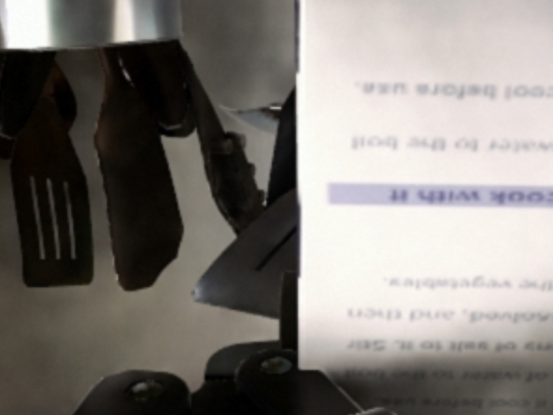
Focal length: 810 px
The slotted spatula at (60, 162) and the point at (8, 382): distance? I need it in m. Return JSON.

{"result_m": 0.171}

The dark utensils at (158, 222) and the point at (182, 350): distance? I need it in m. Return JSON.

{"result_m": 0.181}

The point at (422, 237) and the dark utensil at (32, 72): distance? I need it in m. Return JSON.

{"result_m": 0.333}

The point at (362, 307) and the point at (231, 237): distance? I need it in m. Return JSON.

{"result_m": 0.499}

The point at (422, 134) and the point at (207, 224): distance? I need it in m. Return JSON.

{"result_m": 0.503}

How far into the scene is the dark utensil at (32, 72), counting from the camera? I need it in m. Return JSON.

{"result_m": 0.402}

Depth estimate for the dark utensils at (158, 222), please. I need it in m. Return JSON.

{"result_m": 0.461}

